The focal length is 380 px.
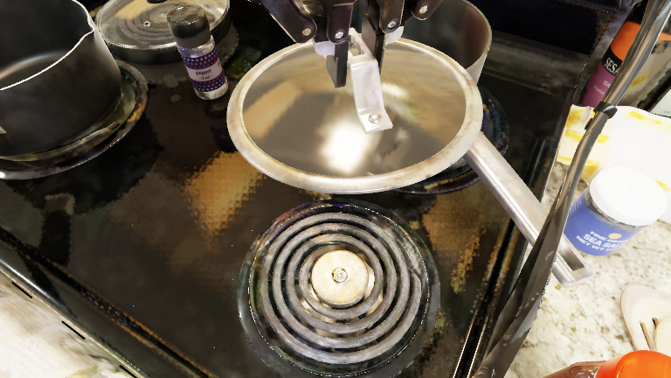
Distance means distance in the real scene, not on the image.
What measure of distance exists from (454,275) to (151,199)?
1.087ft

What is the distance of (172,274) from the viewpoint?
1.203ft

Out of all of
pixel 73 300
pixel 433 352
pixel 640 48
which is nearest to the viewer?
pixel 640 48

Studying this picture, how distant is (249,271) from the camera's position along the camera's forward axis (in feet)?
1.19

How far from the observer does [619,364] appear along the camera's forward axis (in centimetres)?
22.6

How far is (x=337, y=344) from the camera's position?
12.36 inches

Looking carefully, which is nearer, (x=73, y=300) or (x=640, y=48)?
(x=640, y=48)

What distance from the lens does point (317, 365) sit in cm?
32.1

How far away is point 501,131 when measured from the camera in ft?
1.51

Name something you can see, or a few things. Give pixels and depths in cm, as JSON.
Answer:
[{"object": "stove burner coil", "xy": [341, 282], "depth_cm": 34.4}, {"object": "spice jar", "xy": [211, 74], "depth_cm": 48.3}, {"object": "wooden spoon", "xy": [638, 301], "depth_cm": 38.4}]

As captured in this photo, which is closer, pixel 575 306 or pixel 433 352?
pixel 433 352

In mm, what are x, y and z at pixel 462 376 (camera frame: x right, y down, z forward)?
(102, 151, 305)

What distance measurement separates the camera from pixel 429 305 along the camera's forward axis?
0.34 meters

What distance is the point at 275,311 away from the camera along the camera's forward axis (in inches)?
14.48

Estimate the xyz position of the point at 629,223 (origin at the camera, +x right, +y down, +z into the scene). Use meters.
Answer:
(0.287, 0.034, 0.369)

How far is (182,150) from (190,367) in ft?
0.83

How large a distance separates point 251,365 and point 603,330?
0.35 m

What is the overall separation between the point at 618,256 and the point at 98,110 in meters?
0.63
